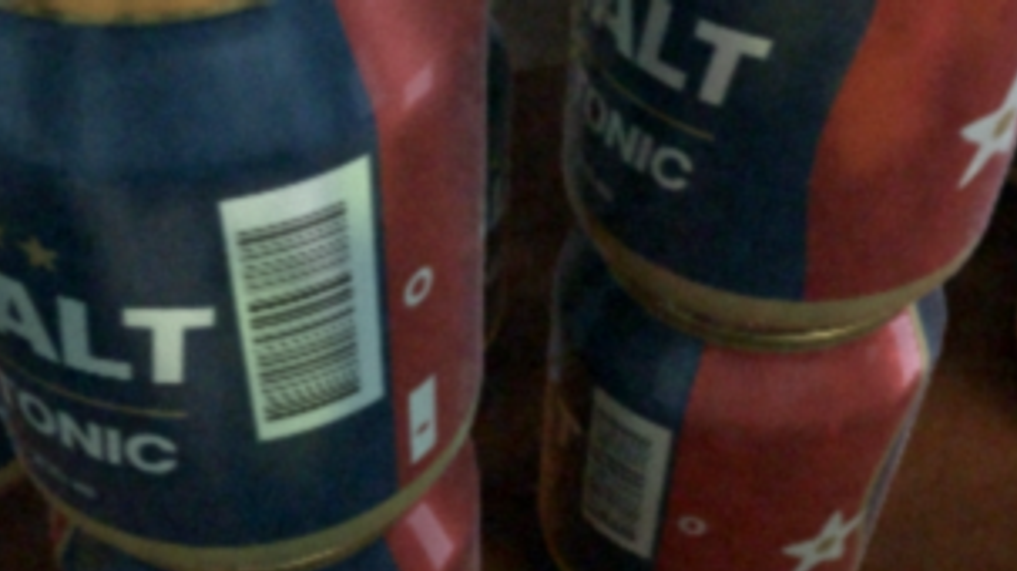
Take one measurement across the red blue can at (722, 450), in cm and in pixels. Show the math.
Real size: about 6.0 cm
Edges: (544, 419), (889, 480)
Size in pixels = sqrt((889 - 544)^2 + (480 - 419)^2) = 350 px
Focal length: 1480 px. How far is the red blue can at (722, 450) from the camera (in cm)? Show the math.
Distance from the camera = focal length * real size / size in pixels = 1480 * 6.0 / 350 = 25.4 cm
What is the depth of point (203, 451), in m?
0.166
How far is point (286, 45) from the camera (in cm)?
13.3
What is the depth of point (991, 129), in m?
0.190
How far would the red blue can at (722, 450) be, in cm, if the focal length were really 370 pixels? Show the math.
Distance from the camera = focal length * real size / size in pixels = 370 * 6.0 / 350 = 6.3 cm
